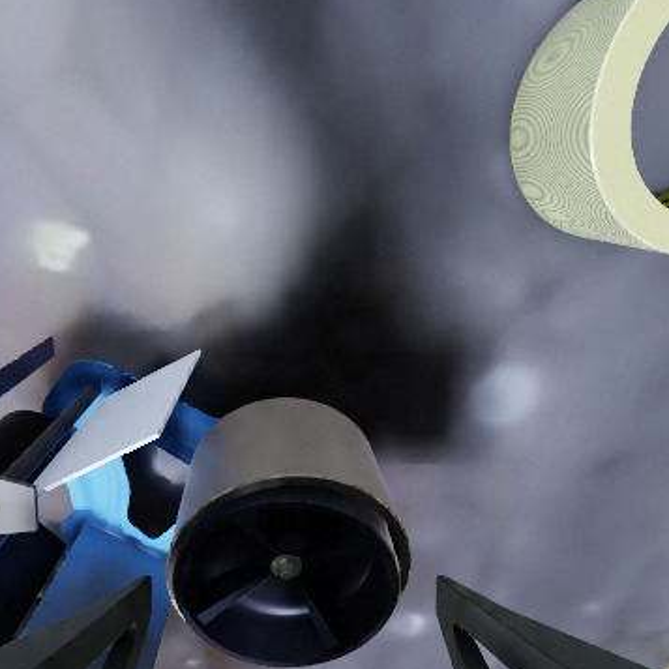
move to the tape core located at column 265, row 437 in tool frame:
10 millimetres left / 53 millimetres up / 7 millimetres forward
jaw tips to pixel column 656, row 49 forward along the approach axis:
30 millimetres
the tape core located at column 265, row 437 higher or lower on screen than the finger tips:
higher
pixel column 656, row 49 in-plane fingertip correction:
144 millimetres right / 201 millimetres up
